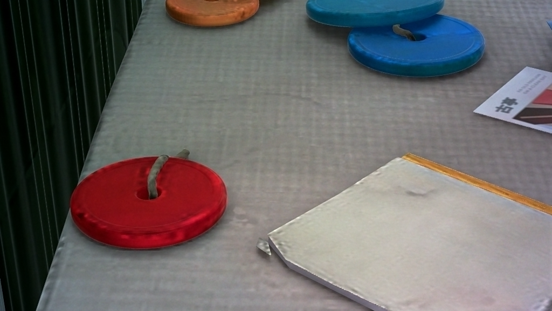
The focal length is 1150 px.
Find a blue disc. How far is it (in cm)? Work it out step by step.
Pixel: (439, 45)
Endpoints: (354, 58), (484, 37)
Apparent size = √((484 - 354)² + (58 - 37)²) = 132 px
True size ≈ 10.8 cm
Distance = focal length × true size / apparent size = 1150 × 10.8 / 132 = 94.1 cm
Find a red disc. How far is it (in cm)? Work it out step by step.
Pixel: (117, 208)
Endpoints: (72, 217), (226, 187)
Apparent size = √((226 - 72)² + (217 - 187)²) = 157 px
True size ≈ 9.8 cm
Distance = focal length × true size / apparent size = 1150 × 9.8 / 157 = 71.8 cm
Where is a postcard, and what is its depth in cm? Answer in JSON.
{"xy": [522, 103], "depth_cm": 84.3}
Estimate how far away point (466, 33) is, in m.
0.935
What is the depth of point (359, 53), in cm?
90.8
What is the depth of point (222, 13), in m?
0.983
